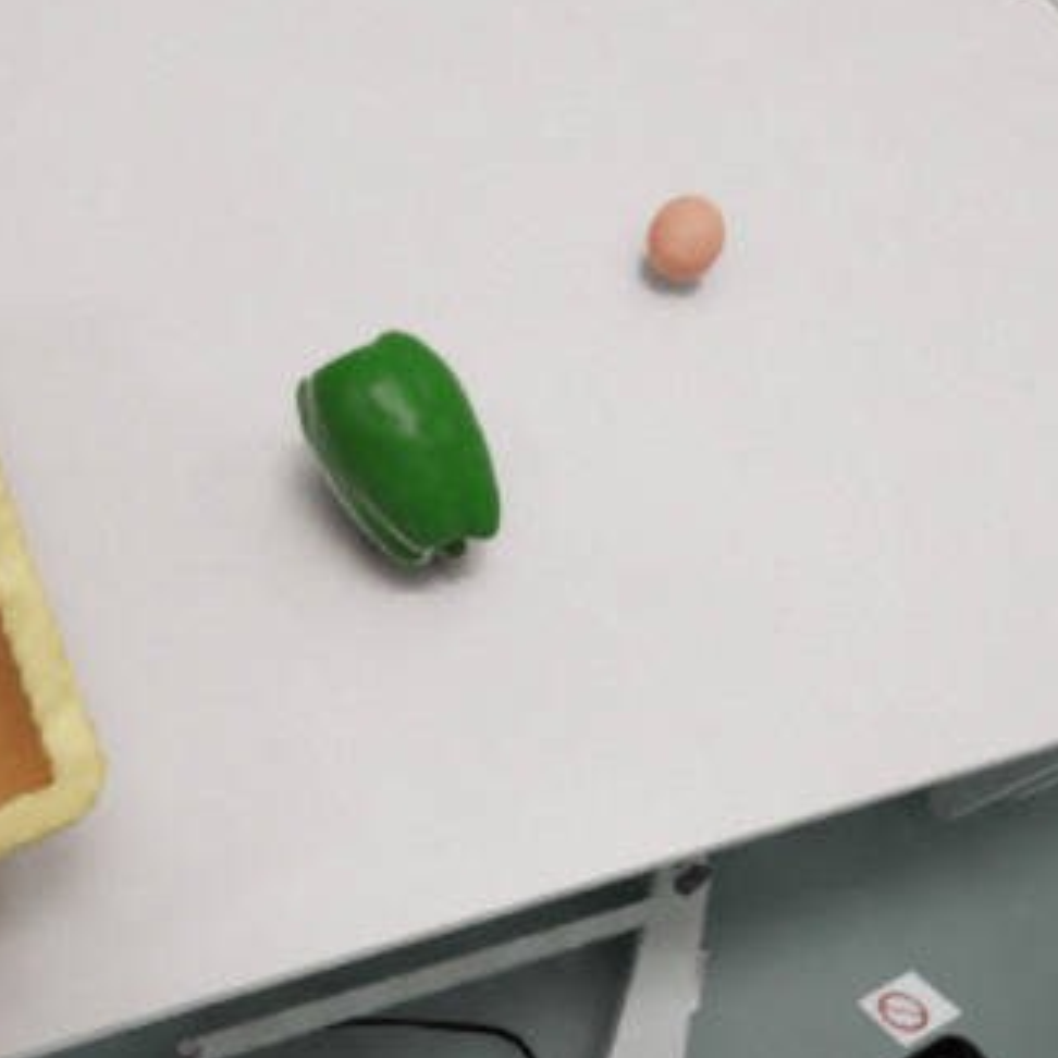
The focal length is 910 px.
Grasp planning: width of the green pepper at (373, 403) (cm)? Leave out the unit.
7.8
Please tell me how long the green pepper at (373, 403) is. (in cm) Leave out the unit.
11.5
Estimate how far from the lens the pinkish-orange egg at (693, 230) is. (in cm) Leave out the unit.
59.2
